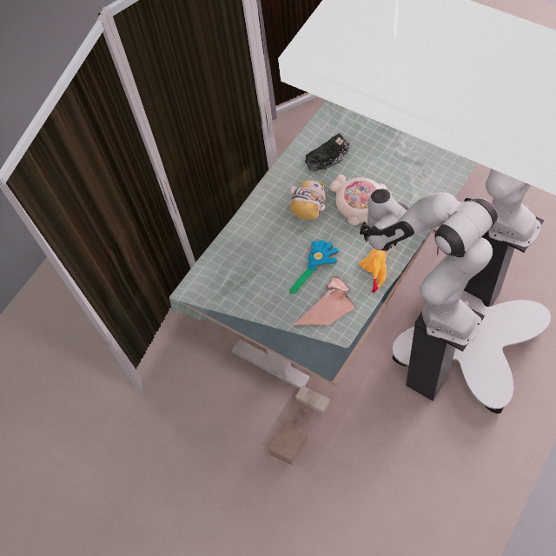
depth of the blue hand clapper located at (315, 257) - 11.0 feet
the pink cloth located at (325, 311) to the blue hand clapper located at (315, 257) straight line - 0.8 feet
the orange rubber chicken located at (379, 259) camera distance - 10.7 feet
